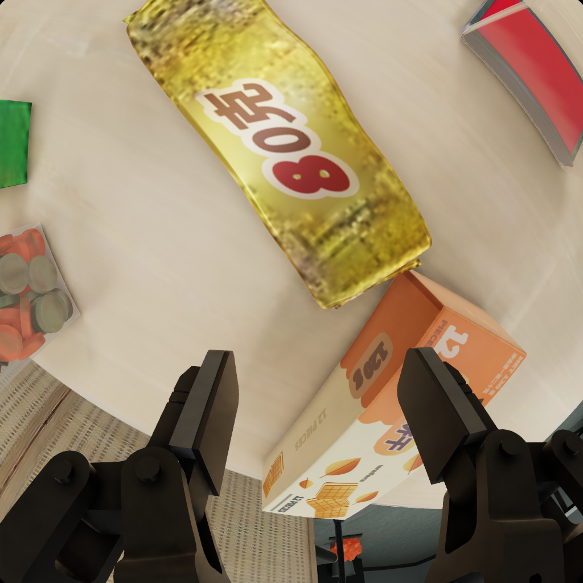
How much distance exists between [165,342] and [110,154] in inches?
5.18

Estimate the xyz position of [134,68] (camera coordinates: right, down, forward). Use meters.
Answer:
(-0.093, -0.131, 0.110)

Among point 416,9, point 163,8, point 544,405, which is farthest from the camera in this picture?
point 544,405

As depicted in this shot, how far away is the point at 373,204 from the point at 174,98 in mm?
92

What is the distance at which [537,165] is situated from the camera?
5.14 inches

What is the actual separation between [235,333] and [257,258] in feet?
0.18

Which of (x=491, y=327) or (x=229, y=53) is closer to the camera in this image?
(x=229, y=53)

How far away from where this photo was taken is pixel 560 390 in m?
0.23

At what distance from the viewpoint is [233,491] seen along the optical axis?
0.76 m

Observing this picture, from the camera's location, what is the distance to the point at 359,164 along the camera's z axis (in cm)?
10.0

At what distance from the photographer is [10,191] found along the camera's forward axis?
0.13 m

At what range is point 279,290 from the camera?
16.8 centimetres

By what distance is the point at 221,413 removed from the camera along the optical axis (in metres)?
0.07

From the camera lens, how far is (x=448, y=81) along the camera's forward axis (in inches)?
4.52

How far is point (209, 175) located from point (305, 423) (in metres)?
0.18

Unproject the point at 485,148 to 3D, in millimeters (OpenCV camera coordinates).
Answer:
(120, -89, 130)

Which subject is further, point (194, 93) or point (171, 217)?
point (171, 217)

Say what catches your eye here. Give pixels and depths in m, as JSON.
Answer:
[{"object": "gold snack packet", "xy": [368, 224], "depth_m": 0.110}]
